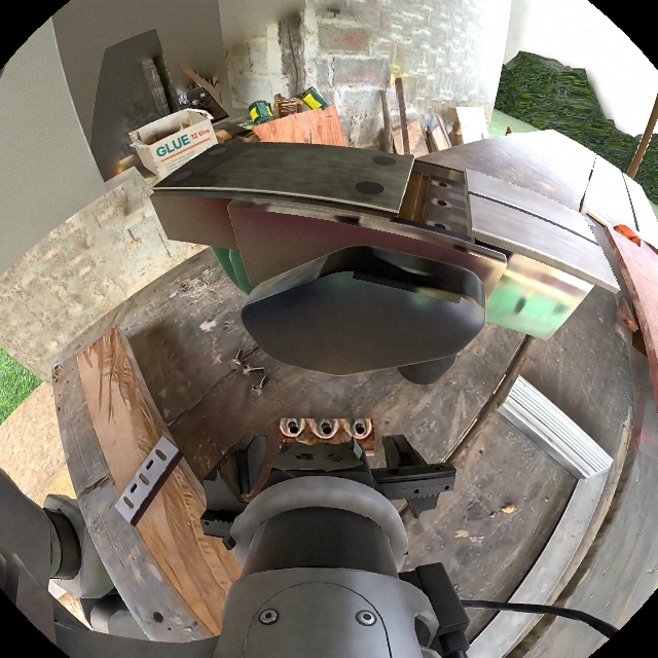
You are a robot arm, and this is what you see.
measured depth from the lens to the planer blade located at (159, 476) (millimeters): 166
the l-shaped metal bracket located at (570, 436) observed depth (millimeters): 188
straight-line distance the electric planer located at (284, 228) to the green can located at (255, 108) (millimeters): 1294
